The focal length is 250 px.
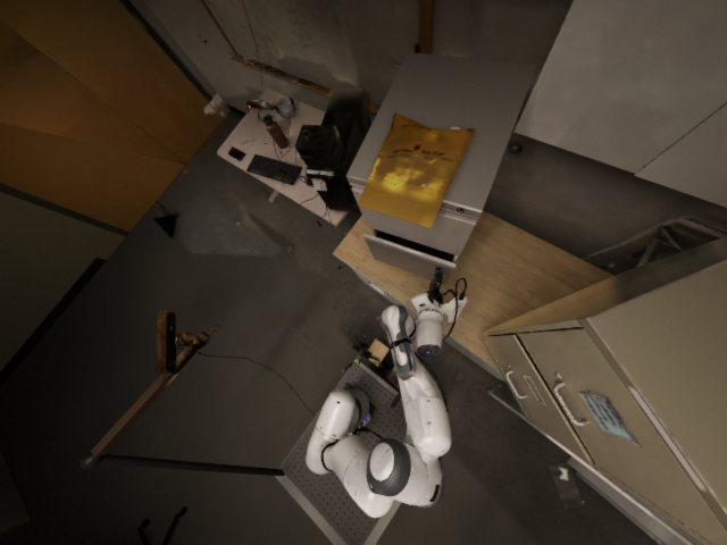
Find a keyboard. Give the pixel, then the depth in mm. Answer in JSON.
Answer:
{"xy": [265, 166], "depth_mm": 1911}

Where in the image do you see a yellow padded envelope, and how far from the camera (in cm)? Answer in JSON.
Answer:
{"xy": [398, 190], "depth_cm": 64.9}

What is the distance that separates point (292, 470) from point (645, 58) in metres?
1.772

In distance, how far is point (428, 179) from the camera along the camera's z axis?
638mm

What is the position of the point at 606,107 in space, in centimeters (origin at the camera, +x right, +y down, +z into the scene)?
(64.7, -44.1, 66.4)

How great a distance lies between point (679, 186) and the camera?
719 millimetres

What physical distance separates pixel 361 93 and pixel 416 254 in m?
1.039

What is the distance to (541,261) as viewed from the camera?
1178mm

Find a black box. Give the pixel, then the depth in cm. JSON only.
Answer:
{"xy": [314, 140], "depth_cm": 116.9}

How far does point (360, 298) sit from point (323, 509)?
140.7 cm

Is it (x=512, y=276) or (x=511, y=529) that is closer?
(x=512, y=276)

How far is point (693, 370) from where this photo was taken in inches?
14.88

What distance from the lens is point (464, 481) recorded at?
172.6 centimetres

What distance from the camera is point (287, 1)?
1.321m

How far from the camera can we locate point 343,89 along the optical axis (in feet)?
4.652

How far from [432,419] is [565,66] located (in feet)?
3.132

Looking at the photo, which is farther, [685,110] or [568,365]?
[685,110]

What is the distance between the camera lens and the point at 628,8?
1.656 ft

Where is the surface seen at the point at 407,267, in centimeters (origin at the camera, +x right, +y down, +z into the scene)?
(20.8, -2.4, 118.4)

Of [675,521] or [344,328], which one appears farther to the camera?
[344,328]
